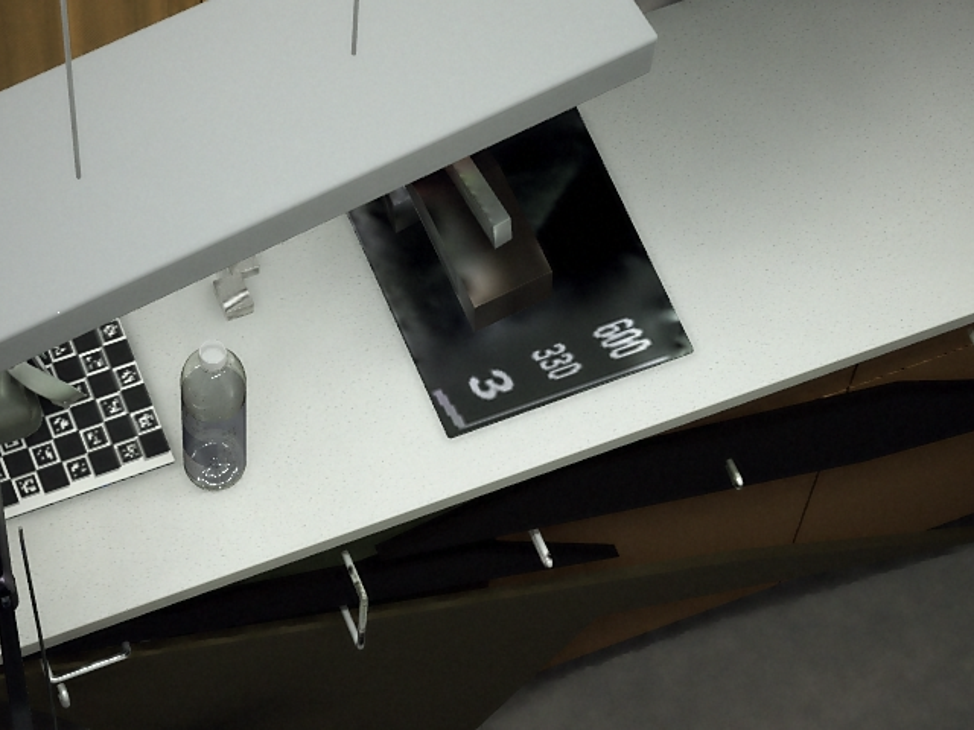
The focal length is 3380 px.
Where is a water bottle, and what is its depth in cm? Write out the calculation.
Pixel: (219, 437)
Edge pixels: (181, 420), (246, 420)
Size in the image = 246 − 181 = 65 px
Actual size ≈ 7.1 cm
Depth = focal length × actual size / size in the image = 3380 × 7.1 / 65 = 369.2 cm
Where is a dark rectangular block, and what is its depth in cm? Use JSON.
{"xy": [496, 253], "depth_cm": 388.9}
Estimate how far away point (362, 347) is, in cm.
397.0
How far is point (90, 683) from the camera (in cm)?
396.8
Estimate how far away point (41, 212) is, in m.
2.31
